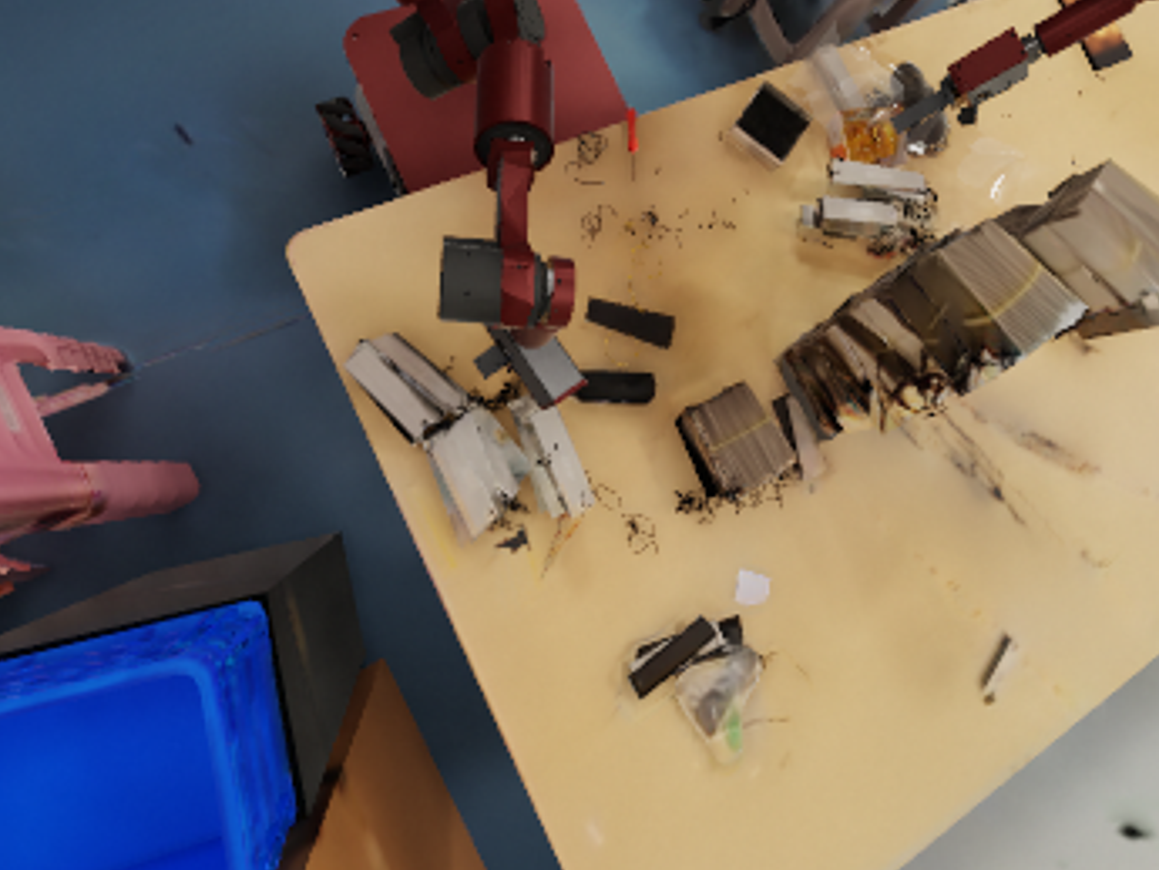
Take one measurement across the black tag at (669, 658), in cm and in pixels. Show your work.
True span ~ 12.3 cm
Edges: (634, 688), (709, 625)
Apparent span = sqrt((709 - 634)**2 + (688 - 625)**2) = 98 px
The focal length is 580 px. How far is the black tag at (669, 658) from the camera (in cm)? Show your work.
Distance from the camera = focal length * true span / apparent span = 580 * 12.3 / 98 = 72.8 cm
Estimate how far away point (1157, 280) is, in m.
0.623
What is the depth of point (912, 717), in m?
0.812
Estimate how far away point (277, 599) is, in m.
0.809
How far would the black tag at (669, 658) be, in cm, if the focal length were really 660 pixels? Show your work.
Distance from the camera = focal length * true span / apparent span = 660 * 12.3 / 98 = 82.8 cm
